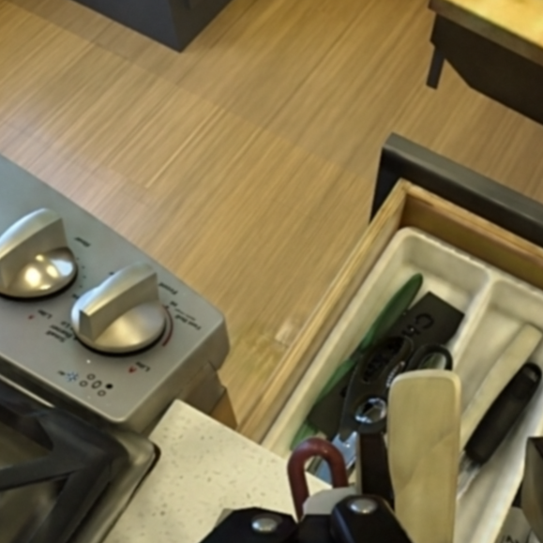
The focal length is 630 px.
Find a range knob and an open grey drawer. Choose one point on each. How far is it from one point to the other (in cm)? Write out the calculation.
Range knob: pixel (113, 316), depth ≈ 36.2 cm
Open grey drawer: pixel (510, 233), depth ≈ 54.4 cm
Difference across the image ≈ 28.3 cm
Depth difference = 54.4 - 36.2 = 18.2 cm
Distance = √(difference across the image² + depth difference²) = √(28.3² + 18.2²) = 33.6 cm
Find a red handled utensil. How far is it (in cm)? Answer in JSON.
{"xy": [298, 457], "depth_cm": 20.5}
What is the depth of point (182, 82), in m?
1.67
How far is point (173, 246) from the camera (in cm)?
146.7
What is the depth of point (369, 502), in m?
0.12
